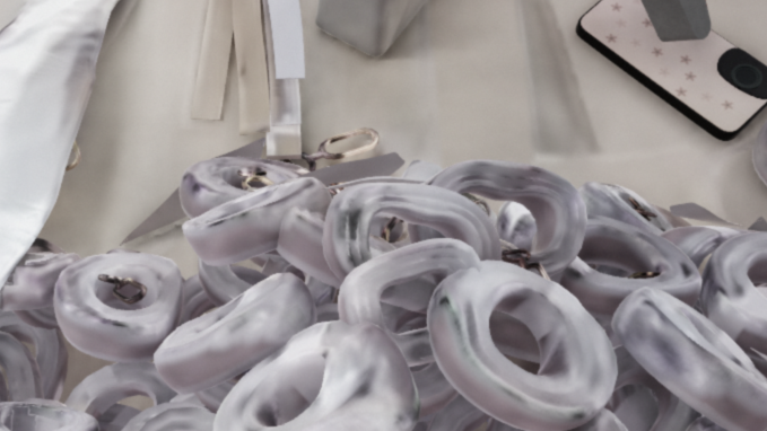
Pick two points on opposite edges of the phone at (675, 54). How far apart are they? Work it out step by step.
Real span: about 15.7 cm
Edge pixels: (600, 0), (759, 114)
Span in pixels = sqrt((759 - 600)^2 + (114 - 0)^2) = 196 px
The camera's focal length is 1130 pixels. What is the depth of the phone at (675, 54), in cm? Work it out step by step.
Distance from the camera = focal length * real span / span in pixels = 1130 * 15.7 / 196 = 90.5 cm
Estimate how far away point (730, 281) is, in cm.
67.3
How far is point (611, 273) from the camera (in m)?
0.767
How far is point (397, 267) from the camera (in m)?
0.576
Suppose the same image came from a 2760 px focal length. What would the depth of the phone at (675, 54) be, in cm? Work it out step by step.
Distance from the camera = focal length * real span / span in pixels = 2760 * 15.7 / 196 = 221.1 cm
